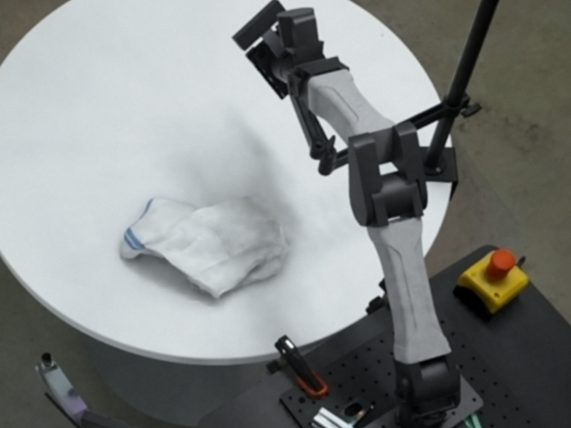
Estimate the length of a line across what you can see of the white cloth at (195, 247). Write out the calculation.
Physical size ≈ 29.7 cm
Opposite edges: (121, 249), (290, 245)
Apparent size = √((290 − 121)² + (249 − 245)²) = 169 px
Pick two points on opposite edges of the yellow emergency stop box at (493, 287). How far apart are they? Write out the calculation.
Physical size ≈ 8.7 cm
Opposite edges: (472, 266), (509, 303)
Apparent size = √((509 − 472)² + (303 − 266)²) = 52 px
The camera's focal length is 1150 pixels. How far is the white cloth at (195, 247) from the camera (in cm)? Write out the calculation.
Depth = focal length × physical size / apparent size = 1150 × 29.7 / 169 = 202.1 cm
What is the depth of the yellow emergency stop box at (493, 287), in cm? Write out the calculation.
Depth = focal length × physical size / apparent size = 1150 × 8.7 / 52 = 192.4 cm
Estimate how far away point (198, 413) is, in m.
2.673
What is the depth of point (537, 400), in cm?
176.8
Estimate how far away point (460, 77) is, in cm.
189.5
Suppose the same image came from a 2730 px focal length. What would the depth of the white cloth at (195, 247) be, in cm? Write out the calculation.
Depth = focal length × physical size / apparent size = 2730 × 29.7 / 169 = 479.8 cm
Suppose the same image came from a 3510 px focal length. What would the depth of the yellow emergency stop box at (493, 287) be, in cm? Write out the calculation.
Depth = focal length × physical size / apparent size = 3510 × 8.7 / 52 = 587.2 cm
